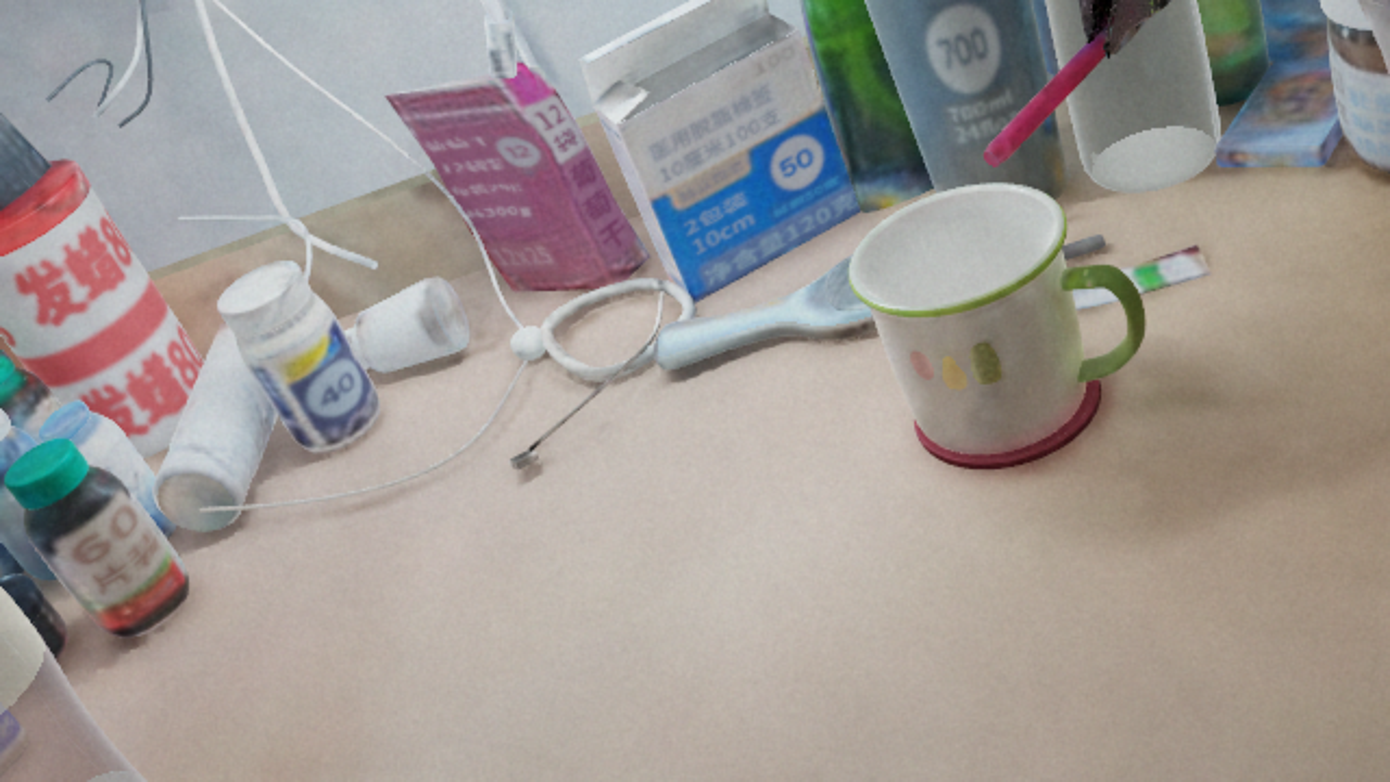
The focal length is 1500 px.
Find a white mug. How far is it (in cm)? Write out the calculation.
Pixel: (932, 289)
Edges: (944, 191), (1061, 425)
Size in the image = sqrt((1061 - 944)^2 + (425 - 191)^2) = 262 px
True size: about 12.2 cm
Depth = focal length * true size / size in the image = 1500 * 12.2 / 262 = 69.8 cm
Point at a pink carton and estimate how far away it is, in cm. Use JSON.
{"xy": [546, 205], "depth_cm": 91.3}
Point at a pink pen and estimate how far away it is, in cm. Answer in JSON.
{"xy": [1024, 120], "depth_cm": 63.1}
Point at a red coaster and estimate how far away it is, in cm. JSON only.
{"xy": [1047, 444], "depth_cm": 68.0}
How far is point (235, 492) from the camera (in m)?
0.86
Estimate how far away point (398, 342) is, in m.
0.93
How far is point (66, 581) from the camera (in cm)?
79.9
